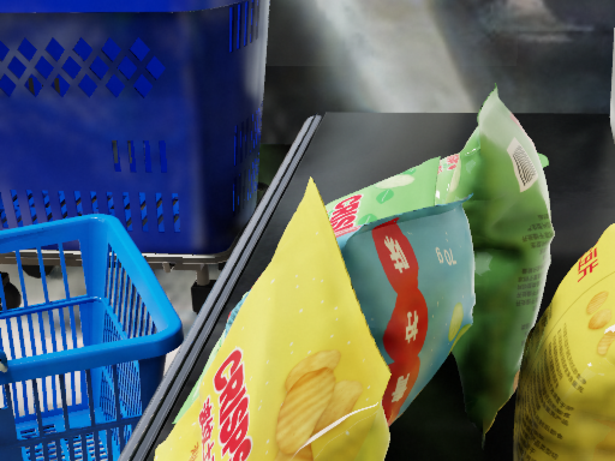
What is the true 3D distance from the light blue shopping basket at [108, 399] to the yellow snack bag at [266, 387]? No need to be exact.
26 in.

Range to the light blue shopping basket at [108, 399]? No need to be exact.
45 in.

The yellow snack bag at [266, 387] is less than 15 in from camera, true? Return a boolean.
False

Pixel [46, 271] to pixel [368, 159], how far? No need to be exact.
19 in.

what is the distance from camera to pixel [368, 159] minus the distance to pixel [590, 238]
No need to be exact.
8 in.

